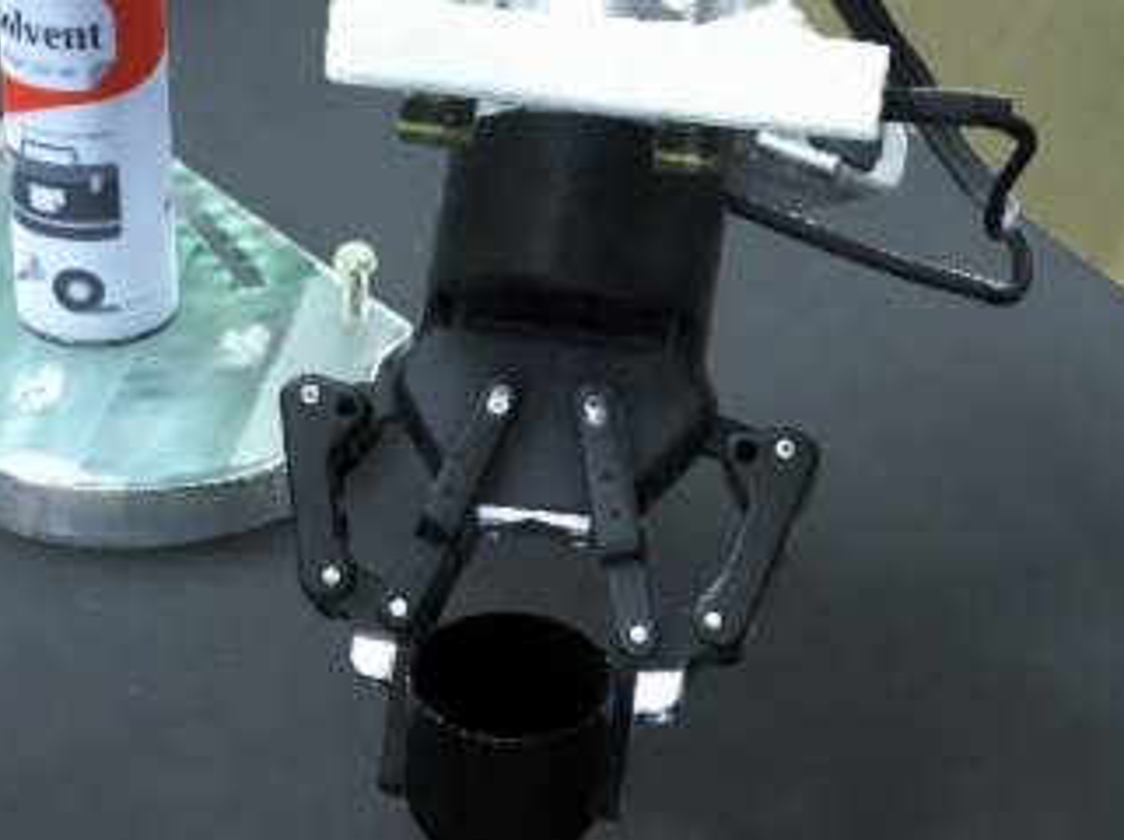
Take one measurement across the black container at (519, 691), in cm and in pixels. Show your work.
True size: about 5.1 cm
Edges: (407, 742), (609, 742)
Size in pixels = 609 - 407 = 202 px
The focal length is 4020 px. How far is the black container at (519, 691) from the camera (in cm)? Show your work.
Depth = focal length * true size / size in pixels = 4020 * 5.1 / 202 = 101.5 cm
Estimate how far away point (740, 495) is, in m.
1.020
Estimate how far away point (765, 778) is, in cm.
111.7
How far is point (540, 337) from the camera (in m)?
1.030
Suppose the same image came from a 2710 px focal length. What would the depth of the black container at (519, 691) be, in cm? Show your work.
Depth = focal length * true size / size in pixels = 2710 * 5.1 / 202 = 68.4 cm
